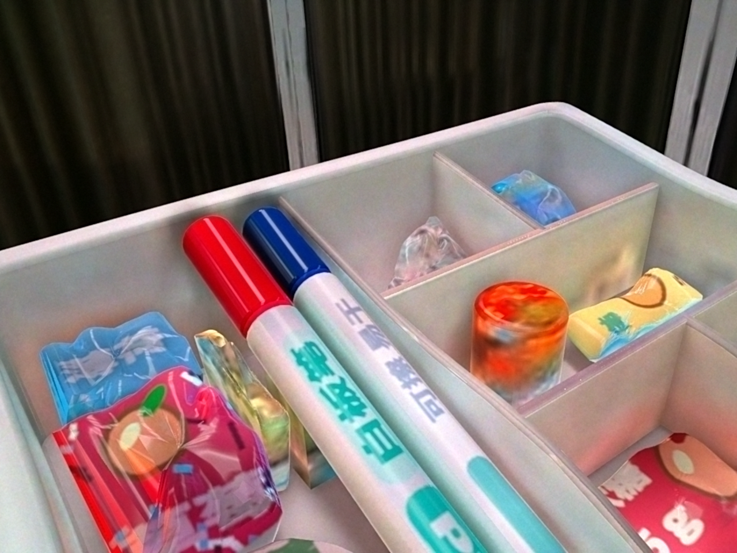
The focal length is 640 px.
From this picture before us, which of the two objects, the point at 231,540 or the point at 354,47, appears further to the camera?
the point at 354,47

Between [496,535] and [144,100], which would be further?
[144,100]

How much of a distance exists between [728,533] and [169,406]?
0.392ft

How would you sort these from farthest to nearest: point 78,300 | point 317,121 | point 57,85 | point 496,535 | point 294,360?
point 317,121 > point 57,85 > point 78,300 > point 294,360 > point 496,535

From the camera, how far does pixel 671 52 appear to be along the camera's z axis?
0.734 m

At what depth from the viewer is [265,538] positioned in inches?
5.03

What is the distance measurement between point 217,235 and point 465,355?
0.078 m

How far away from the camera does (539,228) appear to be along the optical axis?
188 millimetres

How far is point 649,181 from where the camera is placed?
0.709ft

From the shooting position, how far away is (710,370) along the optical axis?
0.152 meters

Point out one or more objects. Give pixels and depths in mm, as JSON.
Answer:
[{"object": "red candy packet", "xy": [184, 438], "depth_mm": 129}, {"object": "red capped marker", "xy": [339, 419], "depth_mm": 132}]

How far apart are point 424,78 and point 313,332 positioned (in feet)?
2.527

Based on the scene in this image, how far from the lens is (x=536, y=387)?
0.548 ft

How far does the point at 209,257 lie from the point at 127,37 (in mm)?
742

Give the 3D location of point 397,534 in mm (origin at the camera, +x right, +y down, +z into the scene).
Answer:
(5, 48, 119)

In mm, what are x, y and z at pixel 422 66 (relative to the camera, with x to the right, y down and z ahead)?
(72, -279, 856)

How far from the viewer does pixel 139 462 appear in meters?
0.124

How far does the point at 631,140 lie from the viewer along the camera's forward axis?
0.736 feet
